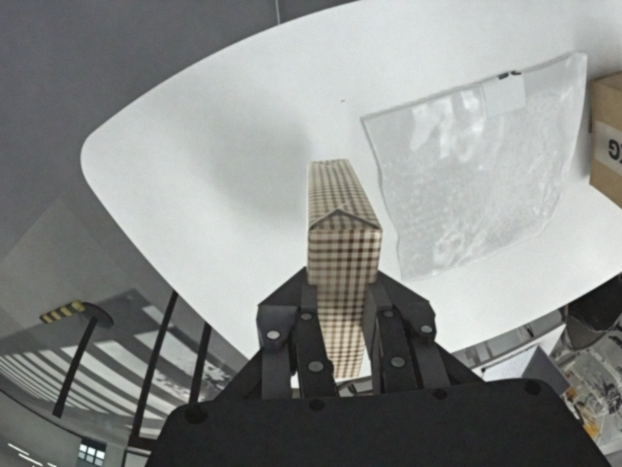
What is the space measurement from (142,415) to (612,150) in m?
1.534

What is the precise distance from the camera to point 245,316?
0.386m

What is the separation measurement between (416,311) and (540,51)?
27.6 cm

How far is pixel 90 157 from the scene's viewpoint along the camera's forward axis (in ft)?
0.733

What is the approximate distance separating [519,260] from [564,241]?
0.095 m

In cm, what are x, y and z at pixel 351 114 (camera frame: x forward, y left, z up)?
(21.9, -3.3, 9.7)

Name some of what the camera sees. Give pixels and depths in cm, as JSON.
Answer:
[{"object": "beige plaid box", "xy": [329, 226], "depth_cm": 10.6}, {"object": "bubble wrap", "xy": [444, 177], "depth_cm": 24.8}]

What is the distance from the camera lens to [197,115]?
0.212 metres

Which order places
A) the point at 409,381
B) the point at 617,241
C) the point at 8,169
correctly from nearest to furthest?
the point at 409,381, the point at 617,241, the point at 8,169

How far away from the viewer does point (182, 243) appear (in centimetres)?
29.8

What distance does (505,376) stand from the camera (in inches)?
37.16

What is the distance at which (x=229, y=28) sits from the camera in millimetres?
761

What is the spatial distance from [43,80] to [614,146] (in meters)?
1.698

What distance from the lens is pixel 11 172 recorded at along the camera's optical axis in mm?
963

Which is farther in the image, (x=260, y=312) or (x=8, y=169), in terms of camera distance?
(x=8, y=169)

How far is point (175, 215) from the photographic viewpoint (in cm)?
27.4

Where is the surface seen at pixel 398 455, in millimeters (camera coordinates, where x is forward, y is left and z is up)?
(35, -14, -35)

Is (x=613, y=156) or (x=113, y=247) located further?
(x=113, y=247)
